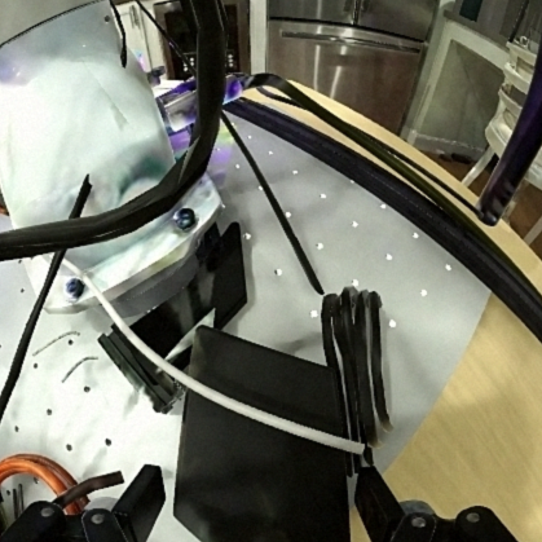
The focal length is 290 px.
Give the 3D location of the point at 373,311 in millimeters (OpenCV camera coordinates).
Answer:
(56, 22, 148)

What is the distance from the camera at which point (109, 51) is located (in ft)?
0.39

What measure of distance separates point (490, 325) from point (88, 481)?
0.30 metres

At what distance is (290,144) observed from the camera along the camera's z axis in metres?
0.29

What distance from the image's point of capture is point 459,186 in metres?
0.28

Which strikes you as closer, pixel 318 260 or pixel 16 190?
pixel 16 190

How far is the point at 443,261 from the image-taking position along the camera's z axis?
21.2cm

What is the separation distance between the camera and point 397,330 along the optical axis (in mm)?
181

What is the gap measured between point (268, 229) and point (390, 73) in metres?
1.55

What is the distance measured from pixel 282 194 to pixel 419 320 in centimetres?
15.4

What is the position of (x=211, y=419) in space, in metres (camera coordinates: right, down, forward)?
(-0.026, 0.065, 0.112)

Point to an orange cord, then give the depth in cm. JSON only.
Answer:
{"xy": [27, 467], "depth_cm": 10.4}

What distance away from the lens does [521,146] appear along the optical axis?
0.17m

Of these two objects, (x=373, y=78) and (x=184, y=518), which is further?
(x=373, y=78)

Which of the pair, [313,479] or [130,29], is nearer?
[313,479]

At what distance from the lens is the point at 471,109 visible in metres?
1.25

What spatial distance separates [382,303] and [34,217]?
0.731 feet

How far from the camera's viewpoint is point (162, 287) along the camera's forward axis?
17.8cm
